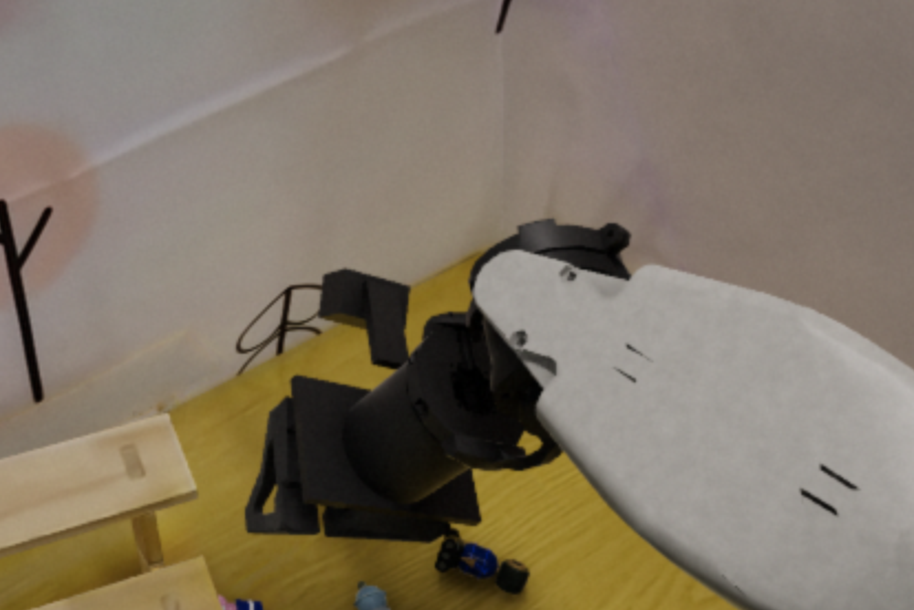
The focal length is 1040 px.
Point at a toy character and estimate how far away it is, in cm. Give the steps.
Location: (458, 558)
Opposite edges: (439, 547), (527, 576)
Size in pixels = √((527 − 439)² + (576 − 547)²) = 93 px
True size ≈ 6.1 cm
Distance = focal length × true size ÷ size in pixels = 1040 × 6.1 ÷ 93 = 68.2 cm
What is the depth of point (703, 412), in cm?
33.4
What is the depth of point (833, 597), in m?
0.30
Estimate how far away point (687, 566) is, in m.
0.32
